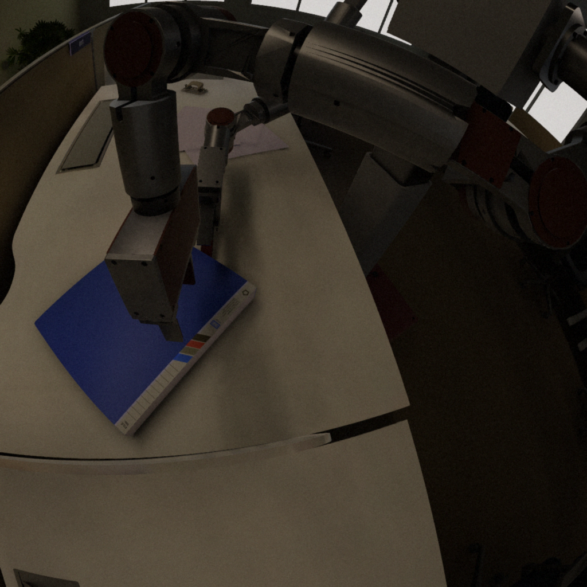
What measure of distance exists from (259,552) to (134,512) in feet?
0.637

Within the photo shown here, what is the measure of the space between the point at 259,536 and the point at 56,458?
0.646 meters

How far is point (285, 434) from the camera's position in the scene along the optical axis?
1.374ft

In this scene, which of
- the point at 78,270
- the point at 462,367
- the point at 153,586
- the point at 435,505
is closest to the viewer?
the point at 153,586

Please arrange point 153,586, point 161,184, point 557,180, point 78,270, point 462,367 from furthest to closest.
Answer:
point 462,367 → point 78,270 → point 153,586 → point 161,184 → point 557,180

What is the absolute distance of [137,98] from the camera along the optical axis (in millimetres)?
167

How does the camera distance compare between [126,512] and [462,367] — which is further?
[462,367]

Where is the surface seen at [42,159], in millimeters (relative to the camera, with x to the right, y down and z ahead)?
(-744, -398, 592)

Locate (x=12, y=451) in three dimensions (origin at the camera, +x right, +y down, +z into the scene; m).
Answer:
(-0.450, 0.253, 0.274)

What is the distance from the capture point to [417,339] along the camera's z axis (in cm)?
148.4

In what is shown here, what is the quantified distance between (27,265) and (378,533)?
83.5cm

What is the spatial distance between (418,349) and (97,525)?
151.2 centimetres

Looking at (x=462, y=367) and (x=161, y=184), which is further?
(x=462, y=367)

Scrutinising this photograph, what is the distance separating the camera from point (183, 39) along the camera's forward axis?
14.4 centimetres

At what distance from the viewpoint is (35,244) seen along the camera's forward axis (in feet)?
1.534

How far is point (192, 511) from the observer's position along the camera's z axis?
337 millimetres

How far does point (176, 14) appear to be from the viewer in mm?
129

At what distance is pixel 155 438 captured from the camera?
0.367 metres

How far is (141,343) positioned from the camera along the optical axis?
1.316 feet

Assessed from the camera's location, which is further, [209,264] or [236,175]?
[236,175]

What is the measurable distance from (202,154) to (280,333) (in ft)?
1.088

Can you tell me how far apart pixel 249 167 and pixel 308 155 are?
0.668 ft

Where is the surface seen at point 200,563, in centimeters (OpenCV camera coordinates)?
(-13.7, 39.7, 29.3)
